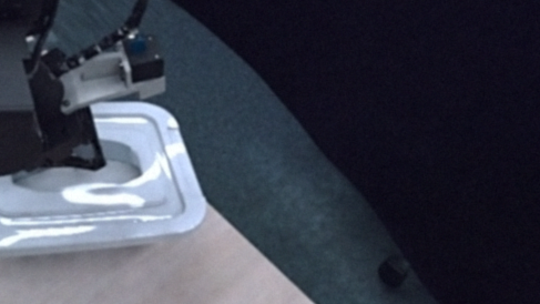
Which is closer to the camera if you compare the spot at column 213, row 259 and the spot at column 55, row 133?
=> spot at column 55, row 133
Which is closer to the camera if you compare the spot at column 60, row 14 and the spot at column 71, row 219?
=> spot at column 71, row 219
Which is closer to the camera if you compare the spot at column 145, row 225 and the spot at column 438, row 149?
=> spot at column 145, row 225
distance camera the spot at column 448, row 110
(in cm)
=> 161.3
